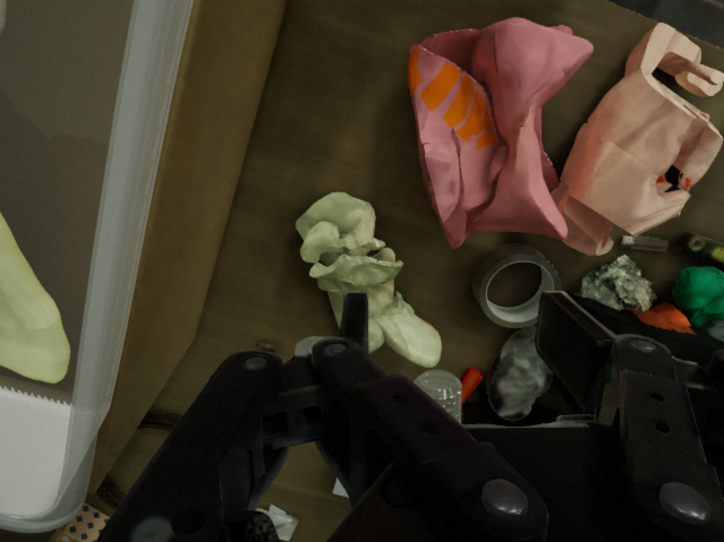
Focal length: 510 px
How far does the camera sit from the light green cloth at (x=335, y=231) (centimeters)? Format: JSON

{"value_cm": 55.4}

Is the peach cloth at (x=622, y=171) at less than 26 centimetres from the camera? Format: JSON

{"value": false}

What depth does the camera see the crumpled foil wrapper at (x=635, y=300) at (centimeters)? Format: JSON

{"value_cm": 60.9}

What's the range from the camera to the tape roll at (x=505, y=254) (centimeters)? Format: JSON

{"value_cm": 58.6}

